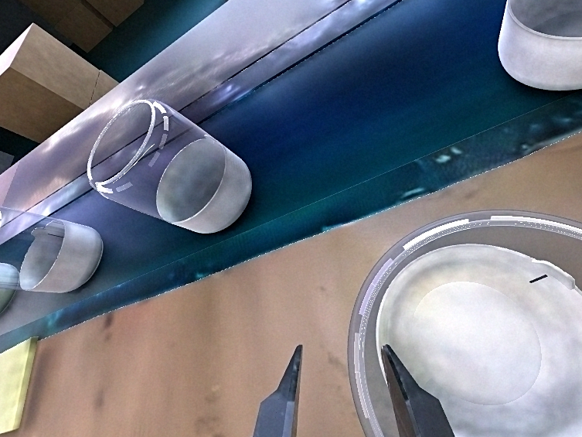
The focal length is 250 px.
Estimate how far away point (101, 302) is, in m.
0.56
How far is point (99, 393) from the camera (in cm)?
46.7
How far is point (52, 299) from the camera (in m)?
0.65
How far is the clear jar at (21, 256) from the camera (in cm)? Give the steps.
Physical span: about 16.1 cm
Opposite edges: (18, 289), (26, 212)
Apparent span = sqrt((26 - 18)^2 + (289 - 212)^2) = 77 px
Distance = focal length * physical span / apparent span = 250 * 16.1 / 77 = 52.3 cm
